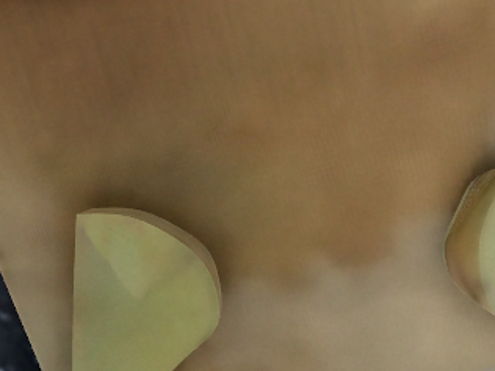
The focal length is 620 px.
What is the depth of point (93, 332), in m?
0.155
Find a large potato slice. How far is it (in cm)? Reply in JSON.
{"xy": [135, 291], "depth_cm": 15.2}
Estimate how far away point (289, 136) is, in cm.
14.6
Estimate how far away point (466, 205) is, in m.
0.146
